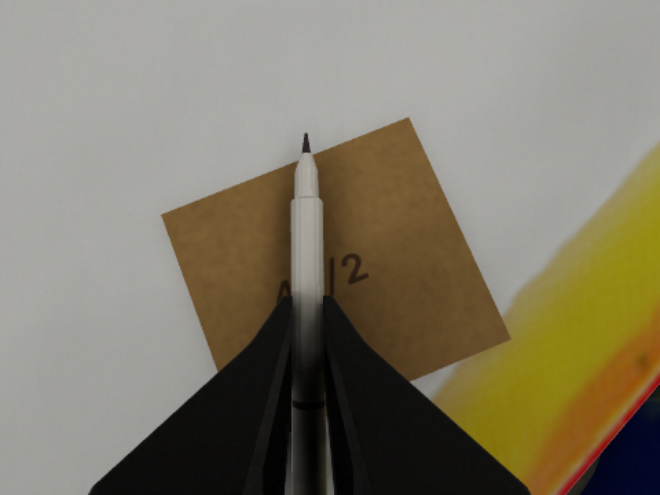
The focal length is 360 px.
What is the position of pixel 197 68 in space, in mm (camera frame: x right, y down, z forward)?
(-56, -75, 144)

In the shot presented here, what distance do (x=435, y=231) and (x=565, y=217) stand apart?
0.052 m

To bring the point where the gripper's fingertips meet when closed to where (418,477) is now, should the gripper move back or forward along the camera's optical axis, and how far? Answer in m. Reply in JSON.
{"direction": "back", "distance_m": 0.072}

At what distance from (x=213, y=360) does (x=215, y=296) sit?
0.079 ft

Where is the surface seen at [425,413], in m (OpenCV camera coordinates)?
(0.015, 0.026, 0.058)

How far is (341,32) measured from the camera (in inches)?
5.91

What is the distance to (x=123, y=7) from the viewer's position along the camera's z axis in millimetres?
145

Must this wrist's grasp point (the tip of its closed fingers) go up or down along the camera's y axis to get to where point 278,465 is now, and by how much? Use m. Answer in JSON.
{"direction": "down", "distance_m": 0.034}

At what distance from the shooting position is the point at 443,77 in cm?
15.1

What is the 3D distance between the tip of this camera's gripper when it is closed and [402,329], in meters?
0.040

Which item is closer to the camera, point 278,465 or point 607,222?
point 278,465

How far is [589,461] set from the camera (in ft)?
0.448

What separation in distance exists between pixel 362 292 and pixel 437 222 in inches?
1.58

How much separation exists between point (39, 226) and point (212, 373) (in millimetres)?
91

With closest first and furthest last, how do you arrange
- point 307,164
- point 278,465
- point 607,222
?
point 278,465 < point 307,164 < point 607,222

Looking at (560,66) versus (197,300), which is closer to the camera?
(197,300)

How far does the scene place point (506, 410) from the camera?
5.38 inches

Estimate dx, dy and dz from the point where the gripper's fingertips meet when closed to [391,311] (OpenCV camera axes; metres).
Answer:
(0.030, 0.004, 0.019)

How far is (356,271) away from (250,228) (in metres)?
0.044

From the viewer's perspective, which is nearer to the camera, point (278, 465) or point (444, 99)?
point (278, 465)

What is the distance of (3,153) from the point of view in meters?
0.135

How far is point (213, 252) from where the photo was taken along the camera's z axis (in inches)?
5.28

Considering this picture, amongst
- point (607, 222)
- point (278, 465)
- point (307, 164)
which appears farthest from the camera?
point (607, 222)

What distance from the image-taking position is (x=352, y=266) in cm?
13.7

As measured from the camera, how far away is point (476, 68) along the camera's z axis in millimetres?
152

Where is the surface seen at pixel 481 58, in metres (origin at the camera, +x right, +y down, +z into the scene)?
(0.062, -0.078, 0.153)
